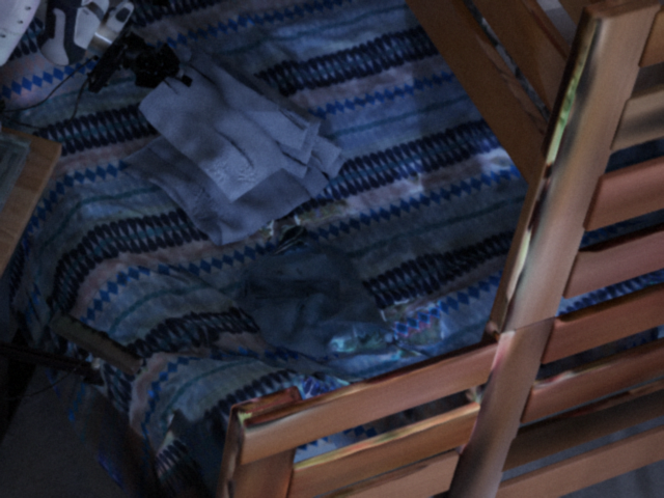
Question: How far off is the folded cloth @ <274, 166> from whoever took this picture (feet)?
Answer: 15.0 feet

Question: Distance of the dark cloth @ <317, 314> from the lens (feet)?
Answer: 14.8 feet

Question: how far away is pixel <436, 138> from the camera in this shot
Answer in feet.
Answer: 16.1 feet

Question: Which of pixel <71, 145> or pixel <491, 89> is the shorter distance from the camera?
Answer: pixel <491, 89>

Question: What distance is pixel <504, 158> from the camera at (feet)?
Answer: 16.0 feet

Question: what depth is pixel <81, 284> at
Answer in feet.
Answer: 15.0 feet

